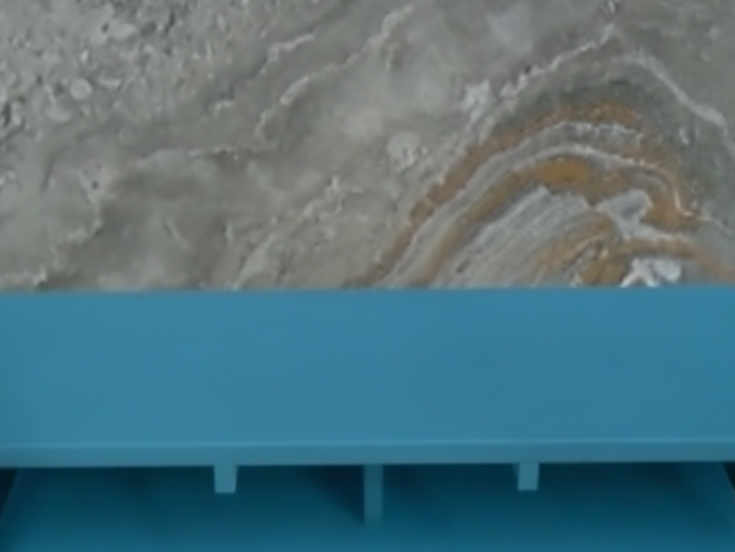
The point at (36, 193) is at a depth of 23.1 centimetres.
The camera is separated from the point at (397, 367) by 7.7 centimetres.
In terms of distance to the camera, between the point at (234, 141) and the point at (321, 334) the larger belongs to the point at (234, 141).
